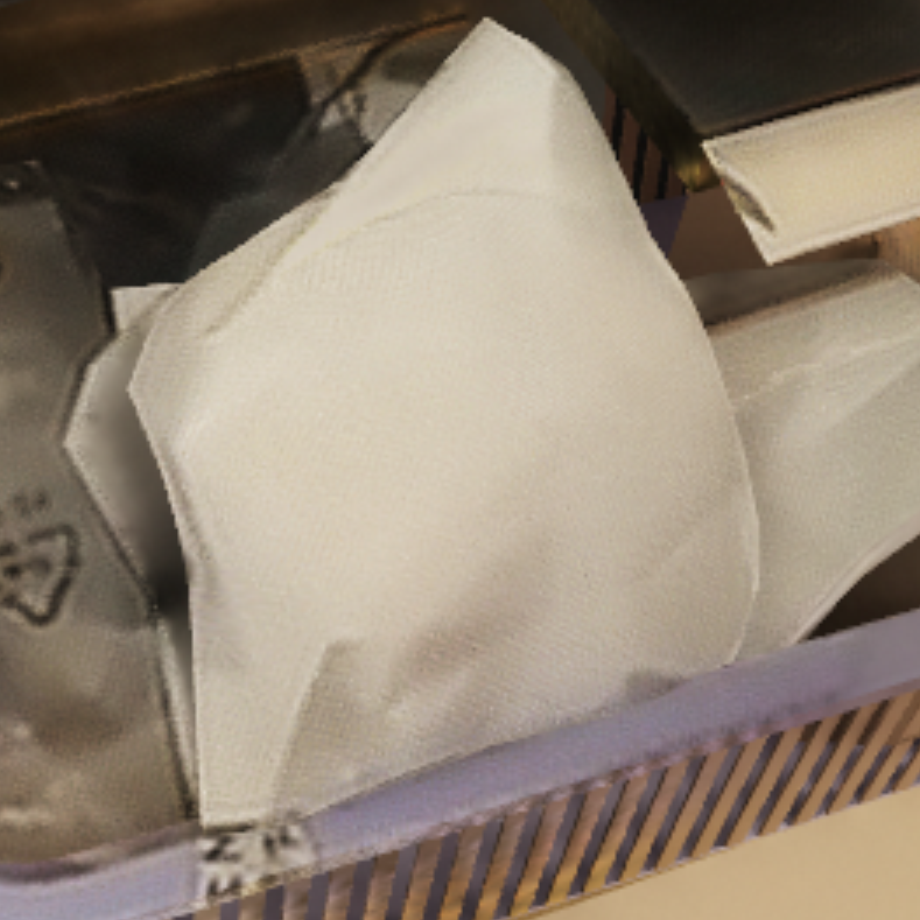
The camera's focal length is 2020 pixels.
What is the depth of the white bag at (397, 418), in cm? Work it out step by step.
Actual size ≈ 13.3 cm
Edges: (320, 192), (509, 741)
Size in pixels = √((509 − 320)² + (741 − 192)²) = 581 px
Distance from the camera = focal length × actual size ÷ size in pixels = 2020 × 13.3 ÷ 581 = 46.2 cm
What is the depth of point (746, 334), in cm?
51.3
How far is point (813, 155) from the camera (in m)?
0.477
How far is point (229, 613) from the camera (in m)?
0.432
